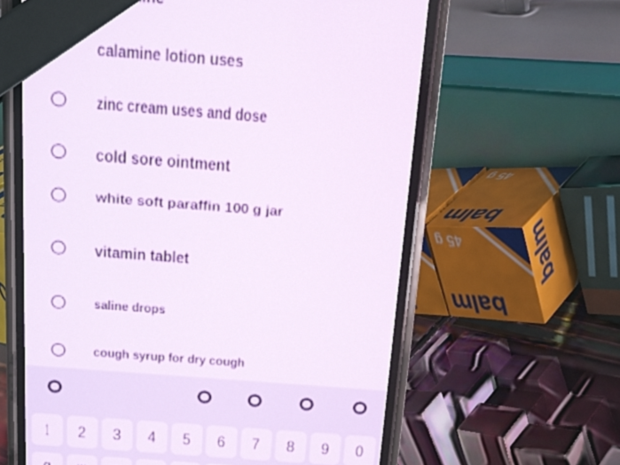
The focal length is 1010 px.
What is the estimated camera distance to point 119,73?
0.177 m

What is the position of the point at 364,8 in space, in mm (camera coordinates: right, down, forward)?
(9, -38, 173)

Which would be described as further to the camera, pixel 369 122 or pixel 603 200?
pixel 603 200

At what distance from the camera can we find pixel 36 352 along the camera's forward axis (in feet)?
0.629

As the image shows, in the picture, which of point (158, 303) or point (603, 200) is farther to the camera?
point (603, 200)

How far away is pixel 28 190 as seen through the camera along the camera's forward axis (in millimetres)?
183

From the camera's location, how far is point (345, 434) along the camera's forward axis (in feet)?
0.642

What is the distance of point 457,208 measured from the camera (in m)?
0.474

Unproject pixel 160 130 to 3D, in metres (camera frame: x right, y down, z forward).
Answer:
(-0.026, -0.018, 0.179)

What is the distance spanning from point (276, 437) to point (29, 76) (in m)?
0.082

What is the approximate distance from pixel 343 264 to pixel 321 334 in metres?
0.014

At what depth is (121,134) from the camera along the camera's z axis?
180 millimetres

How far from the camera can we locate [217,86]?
177 mm

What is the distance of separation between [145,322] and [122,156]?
32 millimetres

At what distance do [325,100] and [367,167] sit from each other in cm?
1.4

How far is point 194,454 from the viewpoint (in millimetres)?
197
